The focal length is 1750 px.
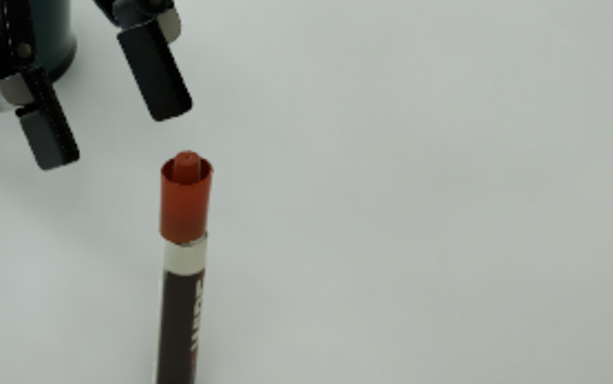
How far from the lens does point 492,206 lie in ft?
2.718

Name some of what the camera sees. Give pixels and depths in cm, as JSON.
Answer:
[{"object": "marker", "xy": [188, 296], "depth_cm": 66.6}]

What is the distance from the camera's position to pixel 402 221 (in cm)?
81.3

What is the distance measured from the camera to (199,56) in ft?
2.961

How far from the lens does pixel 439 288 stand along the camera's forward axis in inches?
30.65

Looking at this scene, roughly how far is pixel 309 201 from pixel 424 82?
0.397 ft

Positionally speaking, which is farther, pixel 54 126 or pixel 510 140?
pixel 510 140

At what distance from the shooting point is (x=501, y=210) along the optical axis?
2.711 ft

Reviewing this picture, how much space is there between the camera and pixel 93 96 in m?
0.866

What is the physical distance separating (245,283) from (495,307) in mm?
110

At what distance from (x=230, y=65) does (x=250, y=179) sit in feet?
0.311

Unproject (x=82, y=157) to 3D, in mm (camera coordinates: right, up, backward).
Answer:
(-106, 16, -826)

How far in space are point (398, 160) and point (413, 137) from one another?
0.068 ft

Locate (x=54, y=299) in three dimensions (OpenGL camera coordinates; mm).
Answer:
(-108, -46, -748)

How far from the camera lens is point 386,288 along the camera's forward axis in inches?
30.51

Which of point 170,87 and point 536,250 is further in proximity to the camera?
point 536,250

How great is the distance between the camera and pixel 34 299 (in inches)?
29.39
